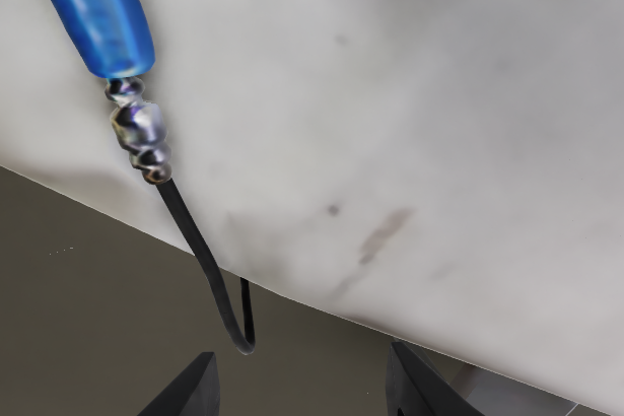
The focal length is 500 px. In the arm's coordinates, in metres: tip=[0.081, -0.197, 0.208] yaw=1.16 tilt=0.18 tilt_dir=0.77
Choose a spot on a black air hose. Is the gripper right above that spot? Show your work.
Black air hose: pixel (218, 290)
Going straight down, the gripper lands at: (243, 112)
Error right in the picture ~ -0.024 m
Error up in the picture ~ -0.104 m
Picture right, in the arm's axes = (cos(yaw), sin(yaw)) = (cos(1.16), sin(1.16)) = (0.399, 0.917)
Picture up, in the arm's axes = (-sin(yaw), cos(yaw)) = (-0.917, 0.399)
Move = error right * picture right + error up * picture up = -0.024 * (0.399, 0.917) + (-0.104) * (-0.917, 0.399) = (0.086, -0.064) m
New position = tip + move = (0.081, -0.197) + (0.086, -0.064) = (0.167, -0.261) m
Distance to move = sqrt(0.086**2 + (-0.064)**2) = 0.107 m
Lined up (within 0.02 m)? 0.107 >= 0.02, so no
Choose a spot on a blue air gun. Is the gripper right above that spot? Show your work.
Blue air gun: pixel (101, 3)
Going straight down, the gripper lands at: (243, 112)
Error right in the picture ~ -0.052 m
Error up in the picture ~ 0.055 m
Picture right, in the arm's axes = (cos(yaw), sin(yaw)) = (cos(1.16), sin(1.16)) = (0.399, 0.917)
Picture up, in the arm's axes = (-sin(yaw), cos(yaw)) = (-0.917, 0.399)
Move = error right * picture right + error up * picture up = -0.052 * (0.399, 0.917) + 0.055 * (-0.917, 0.399) = (-0.071, -0.026) m
New position = tip + move = (0.081, -0.197) + (-0.071, -0.026) = (0.010, -0.223) m
Distance to move = sqrt((-0.071)**2 + (-0.026)**2) = 0.076 m
Lined up (within 0.02 m)? 0.076 >= 0.02, so no
